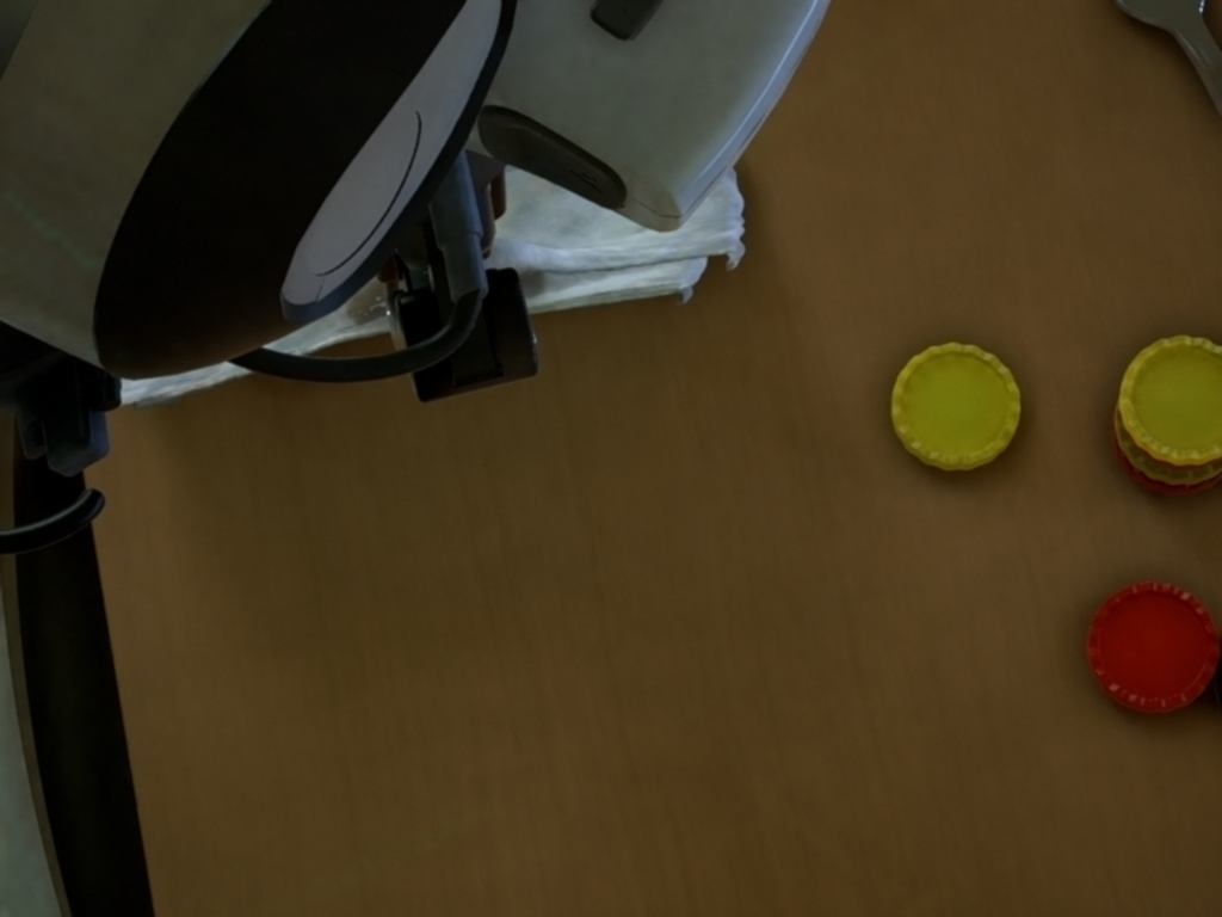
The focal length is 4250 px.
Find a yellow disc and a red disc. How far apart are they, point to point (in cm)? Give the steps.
Yellow disc: at (966, 399), depth ≈ 106.9 cm
Red disc: at (1139, 633), depth ≈ 105.1 cm
Offset across the image ≈ 7.1 cm
Depth offset = 106.9 - 105.1 = 1.8 cm
Distance = √(offset across the image² + depth offset²) = √(7.1² + 1.8²) = 7.3 cm
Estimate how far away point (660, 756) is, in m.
1.05
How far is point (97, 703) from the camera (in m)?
1.31
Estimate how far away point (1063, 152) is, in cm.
109.4
